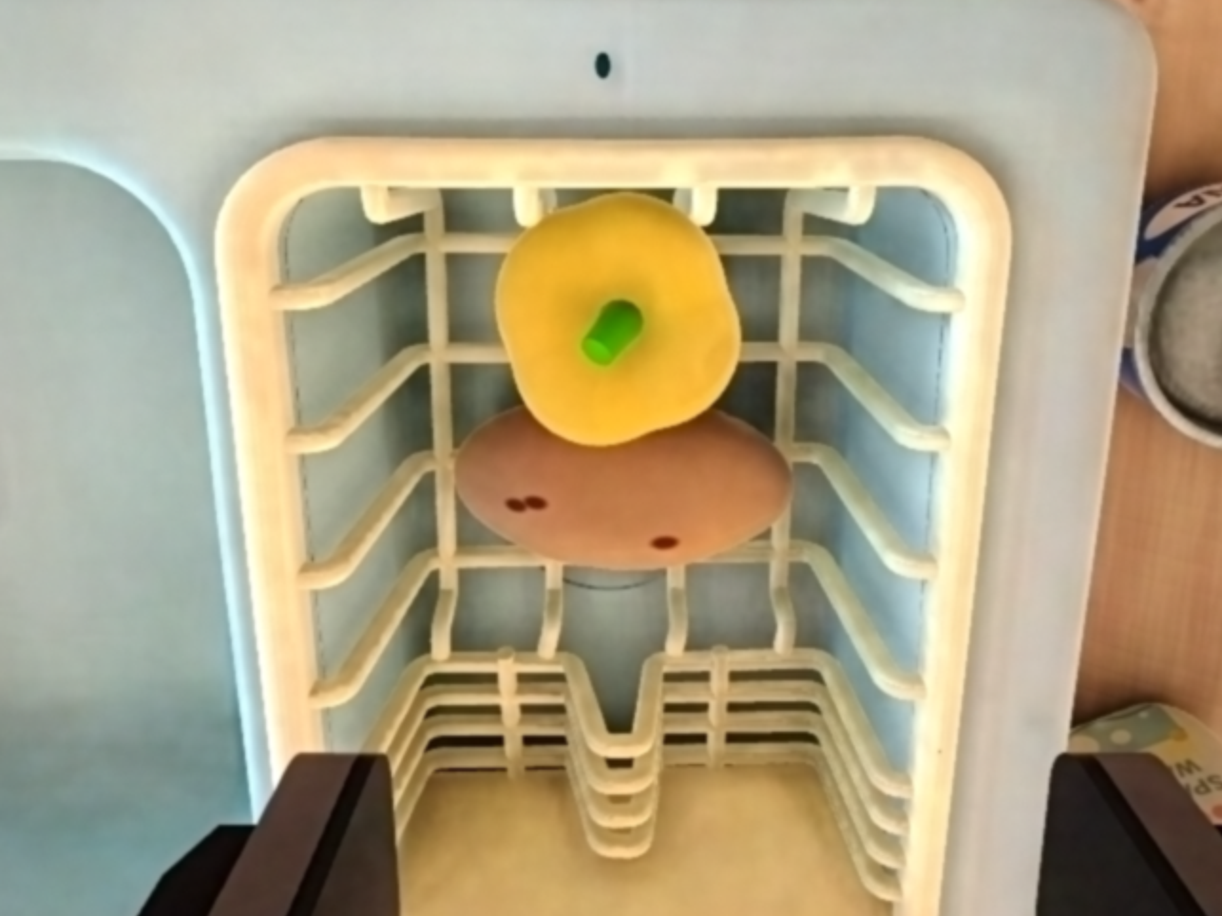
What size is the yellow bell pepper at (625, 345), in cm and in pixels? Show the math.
Real size: about 4.2 cm
Opposite edges: (580, 203), (653, 431)
Apparent size = sqrt((653 - 580)^2 + (431 - 203)^2) = 239 px
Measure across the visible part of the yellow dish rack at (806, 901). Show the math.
Real size: about 12.9 cm
Opposite edges: (250, 591), (974, 591)
Apparent size = 974 - 250 = 724 px
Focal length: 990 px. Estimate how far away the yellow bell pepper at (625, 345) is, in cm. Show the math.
Distance from the camera = focal length * real size / apparent size = 990 * 4.2 / 239 = 17.4 cm
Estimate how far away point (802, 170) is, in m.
0.160
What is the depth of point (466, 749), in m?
0.234
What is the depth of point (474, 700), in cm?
22.7
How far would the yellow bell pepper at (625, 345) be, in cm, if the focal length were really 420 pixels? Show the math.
Distance from the camera = focal length * real size / apparent size = 420 * 4.2 / 239 = 7.4 cm
